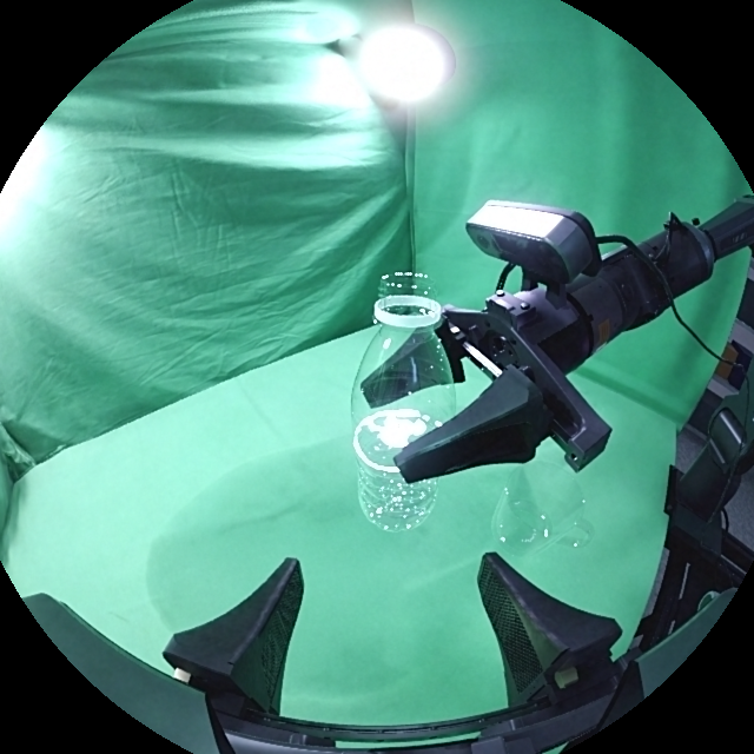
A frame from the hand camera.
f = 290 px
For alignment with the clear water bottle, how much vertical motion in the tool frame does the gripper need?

3.5 inches up

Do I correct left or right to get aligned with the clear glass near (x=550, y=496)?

right

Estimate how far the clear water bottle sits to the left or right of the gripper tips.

0.2 inches to the left

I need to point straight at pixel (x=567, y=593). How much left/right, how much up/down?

7.6 inches to the right, then 5.8 inches down

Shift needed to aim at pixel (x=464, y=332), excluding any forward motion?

2.2 inches to the right, then 4.3 inches up

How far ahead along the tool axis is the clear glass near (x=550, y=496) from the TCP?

6.0 inches

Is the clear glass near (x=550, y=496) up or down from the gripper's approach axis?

down

